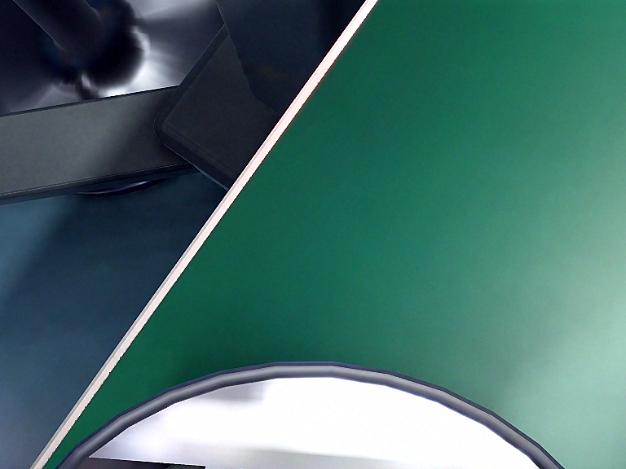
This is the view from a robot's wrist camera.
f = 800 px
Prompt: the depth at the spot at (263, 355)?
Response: 16 cm

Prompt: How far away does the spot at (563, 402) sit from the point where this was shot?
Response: 16 cm

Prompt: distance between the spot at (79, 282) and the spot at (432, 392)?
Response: 92 cm

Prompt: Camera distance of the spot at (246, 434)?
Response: 9 cm

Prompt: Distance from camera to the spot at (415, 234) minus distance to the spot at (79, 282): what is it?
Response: -80 cm

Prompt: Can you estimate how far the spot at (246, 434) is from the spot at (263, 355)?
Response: 7 cm

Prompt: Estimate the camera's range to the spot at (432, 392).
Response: 9 cm

